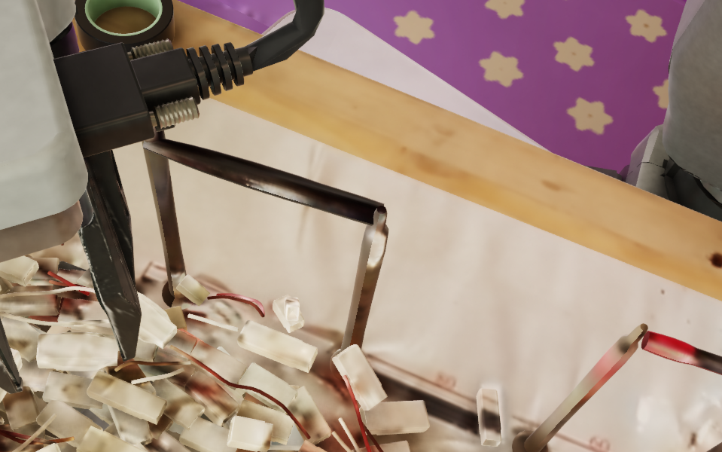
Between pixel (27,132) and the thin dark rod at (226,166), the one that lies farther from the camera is the thin dark rod at (226,166).
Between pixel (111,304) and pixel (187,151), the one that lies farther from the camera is pixel (187,151).
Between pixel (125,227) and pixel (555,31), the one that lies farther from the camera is pixel (555,31).
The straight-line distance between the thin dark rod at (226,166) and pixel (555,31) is 0.82 metres.
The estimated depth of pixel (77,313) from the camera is 0.38 metres.
